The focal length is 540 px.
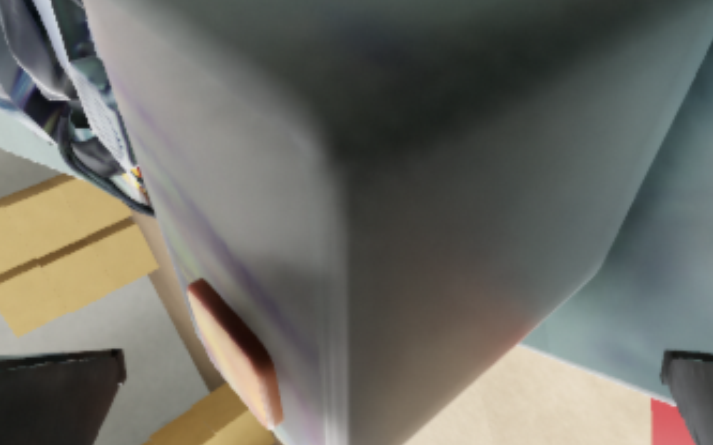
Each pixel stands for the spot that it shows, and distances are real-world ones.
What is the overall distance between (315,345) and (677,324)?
10.9cm

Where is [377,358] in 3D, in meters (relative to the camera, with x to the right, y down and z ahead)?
(0.003, 0.019, 0.075)

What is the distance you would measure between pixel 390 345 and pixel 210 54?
0.143ft

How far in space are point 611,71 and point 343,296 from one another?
49 millimetres

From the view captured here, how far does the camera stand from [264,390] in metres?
0.09

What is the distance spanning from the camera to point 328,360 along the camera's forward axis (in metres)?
0.07

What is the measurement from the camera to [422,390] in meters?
0.10

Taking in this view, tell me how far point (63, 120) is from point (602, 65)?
0.29m

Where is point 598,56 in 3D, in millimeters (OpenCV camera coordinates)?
(32, -21, 71)

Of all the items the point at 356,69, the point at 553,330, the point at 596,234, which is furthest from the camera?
the point at 553,330

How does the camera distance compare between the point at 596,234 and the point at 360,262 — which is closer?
the point at 360,262

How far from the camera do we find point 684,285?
128mm

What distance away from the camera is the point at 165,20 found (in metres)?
0.06

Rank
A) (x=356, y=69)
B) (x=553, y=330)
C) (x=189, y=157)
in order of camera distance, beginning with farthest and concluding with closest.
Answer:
(x=553, y=330)
(x=189, y=157)
(x=356, y=69)

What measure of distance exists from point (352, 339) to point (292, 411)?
0.04 m

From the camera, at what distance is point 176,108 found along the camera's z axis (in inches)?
2.68

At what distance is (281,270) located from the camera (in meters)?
0.07

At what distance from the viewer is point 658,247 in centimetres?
12.9

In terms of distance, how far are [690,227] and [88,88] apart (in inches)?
8.81

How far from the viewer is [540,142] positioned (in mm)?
72

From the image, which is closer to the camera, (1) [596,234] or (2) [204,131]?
(2) [204,131]

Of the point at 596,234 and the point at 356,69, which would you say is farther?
the point at 596,234

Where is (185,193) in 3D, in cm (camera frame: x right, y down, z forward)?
(-2.5, -0.4, 8.2)
